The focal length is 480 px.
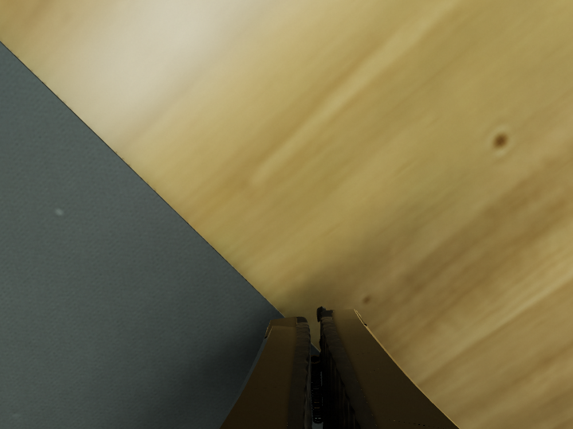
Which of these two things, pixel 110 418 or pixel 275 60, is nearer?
pixel 275 60

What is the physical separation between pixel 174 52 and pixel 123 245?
0.041m

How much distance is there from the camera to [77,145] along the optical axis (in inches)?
3.72

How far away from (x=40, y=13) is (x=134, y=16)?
1.7 centimetres

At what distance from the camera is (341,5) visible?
8.6 cm

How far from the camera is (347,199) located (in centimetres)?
9.7

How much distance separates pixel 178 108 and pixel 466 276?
68mm

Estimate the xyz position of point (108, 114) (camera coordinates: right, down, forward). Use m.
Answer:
(-0.034, -0.019, 0.093)

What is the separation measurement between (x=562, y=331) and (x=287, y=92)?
0.078m

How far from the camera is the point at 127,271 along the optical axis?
10.2cm

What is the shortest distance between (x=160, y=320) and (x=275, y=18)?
67 millimetres

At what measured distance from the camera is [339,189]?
0.316 feet

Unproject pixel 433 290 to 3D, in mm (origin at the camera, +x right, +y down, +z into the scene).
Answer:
(31, 16, 102)

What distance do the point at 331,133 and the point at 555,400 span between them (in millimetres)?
81

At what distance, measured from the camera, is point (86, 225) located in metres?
0.099

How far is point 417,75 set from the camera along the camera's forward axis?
0.089 metres

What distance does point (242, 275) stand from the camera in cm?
10.3

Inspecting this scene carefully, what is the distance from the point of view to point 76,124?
0.306ft

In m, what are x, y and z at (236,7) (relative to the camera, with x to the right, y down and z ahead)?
(-0.009, -0.037, 0.087)

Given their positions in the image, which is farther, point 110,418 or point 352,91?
point 110,418
